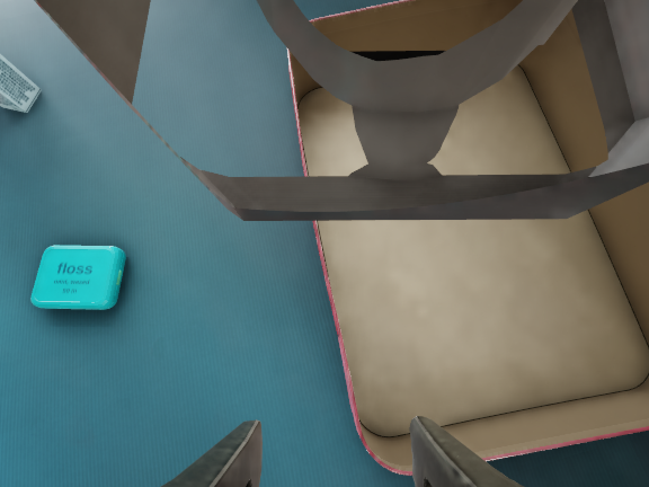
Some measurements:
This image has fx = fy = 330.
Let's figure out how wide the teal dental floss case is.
2.1 inches.
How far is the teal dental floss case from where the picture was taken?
8.5 inches.
